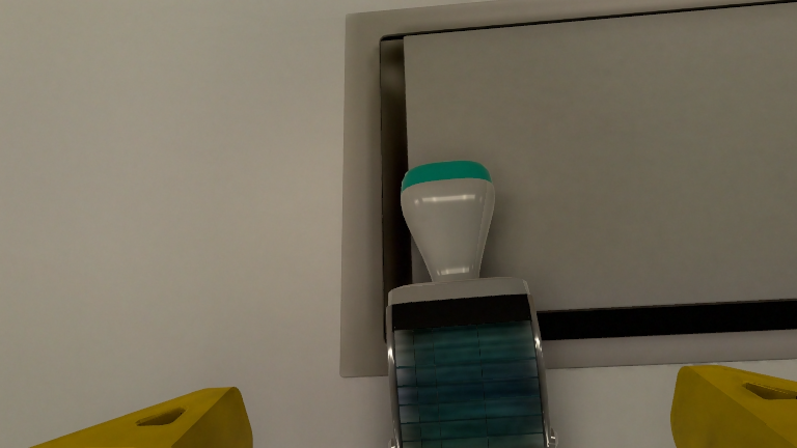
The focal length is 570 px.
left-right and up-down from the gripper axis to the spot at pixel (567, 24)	0.05 m to the right, then 0.04 m up.
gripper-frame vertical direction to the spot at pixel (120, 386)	Down.
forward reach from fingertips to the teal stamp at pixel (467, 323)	0.04 m.
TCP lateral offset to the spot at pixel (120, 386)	0.09 m to the left.
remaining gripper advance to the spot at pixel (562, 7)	0.15 m.
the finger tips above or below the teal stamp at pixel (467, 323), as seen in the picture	Below.
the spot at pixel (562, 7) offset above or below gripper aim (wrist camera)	0.04 m up.
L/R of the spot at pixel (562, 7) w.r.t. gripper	Right.
